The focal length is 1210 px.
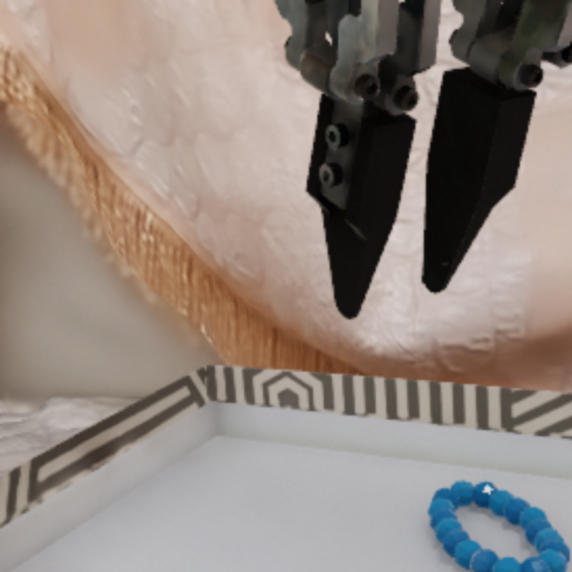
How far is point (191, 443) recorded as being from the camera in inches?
22.28

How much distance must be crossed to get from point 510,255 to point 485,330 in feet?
0.114

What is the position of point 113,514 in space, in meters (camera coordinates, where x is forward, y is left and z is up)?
(0.503, 0.072, -0.096)

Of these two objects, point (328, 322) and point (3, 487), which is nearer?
point (3, 487)

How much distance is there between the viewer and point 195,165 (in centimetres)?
62.4

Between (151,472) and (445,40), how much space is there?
0.249 metres

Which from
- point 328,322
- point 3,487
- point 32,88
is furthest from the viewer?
point 32,88

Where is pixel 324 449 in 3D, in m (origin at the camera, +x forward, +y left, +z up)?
(0.555, -0.018, -0.075)

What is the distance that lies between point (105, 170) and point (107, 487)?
21.6cm

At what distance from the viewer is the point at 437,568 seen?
432mm

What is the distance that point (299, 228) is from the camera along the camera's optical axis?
0.598m

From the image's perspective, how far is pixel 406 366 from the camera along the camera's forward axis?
0.564m

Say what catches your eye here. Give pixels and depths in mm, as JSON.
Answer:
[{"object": "blue beaded bracelet", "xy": [554, 543], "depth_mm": 423}]

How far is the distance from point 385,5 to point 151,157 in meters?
0.414

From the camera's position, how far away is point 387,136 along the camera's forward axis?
27.4 cm

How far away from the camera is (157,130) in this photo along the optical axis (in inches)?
25.00

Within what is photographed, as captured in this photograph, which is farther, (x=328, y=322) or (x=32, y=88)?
(x=32, y=88)

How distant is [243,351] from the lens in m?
0.637
